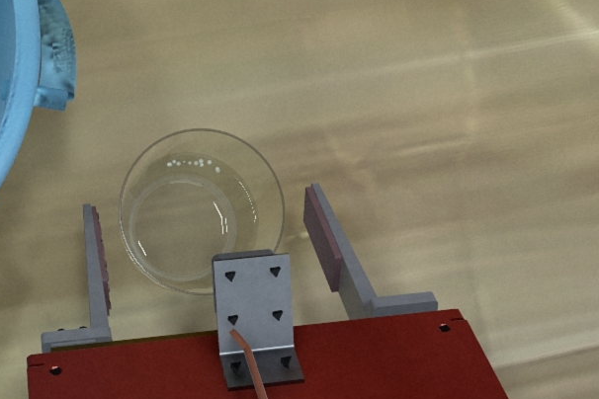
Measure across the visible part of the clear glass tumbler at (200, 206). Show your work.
Physical size ~ 7.7 cm
Opposite edges: (127, 256), (267, 161)
Size in pixels = sqrt((267 - 127)**2 + (256 - 161)**2) = 169 px
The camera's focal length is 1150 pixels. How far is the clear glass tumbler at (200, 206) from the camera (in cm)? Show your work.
Depth = focal length * physical size / size in pixels = 1150 * 7.7 / 169 = 52.4 cm
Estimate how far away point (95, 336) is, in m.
0.422
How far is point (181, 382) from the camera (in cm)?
40.0
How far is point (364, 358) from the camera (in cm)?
41.1
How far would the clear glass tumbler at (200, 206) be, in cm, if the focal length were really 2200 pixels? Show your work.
Depth = focal length * physical size / size in pixels = 2200 * 7.7 / 169 = 100.2 cm
